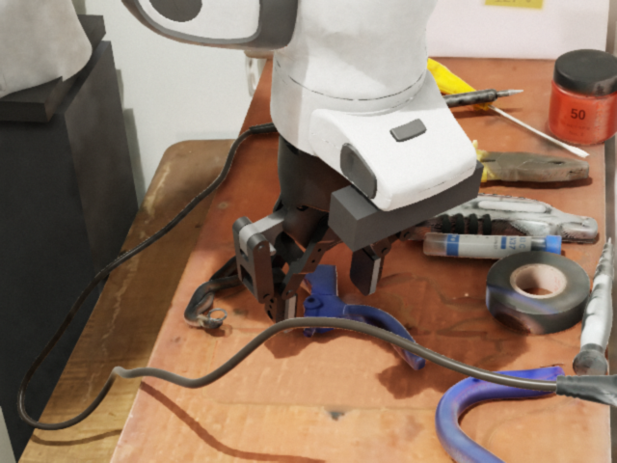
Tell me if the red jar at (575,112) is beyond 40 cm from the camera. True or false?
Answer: true
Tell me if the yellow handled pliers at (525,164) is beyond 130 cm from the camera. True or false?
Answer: false
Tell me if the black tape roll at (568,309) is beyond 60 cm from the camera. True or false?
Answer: true
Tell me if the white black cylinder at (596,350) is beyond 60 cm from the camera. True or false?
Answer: true
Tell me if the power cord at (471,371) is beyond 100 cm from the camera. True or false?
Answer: false
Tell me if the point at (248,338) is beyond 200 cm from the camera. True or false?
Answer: false
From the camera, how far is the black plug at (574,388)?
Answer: It's 58.3 cm away.
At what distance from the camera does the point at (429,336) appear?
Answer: It's about 86.2 cm away.
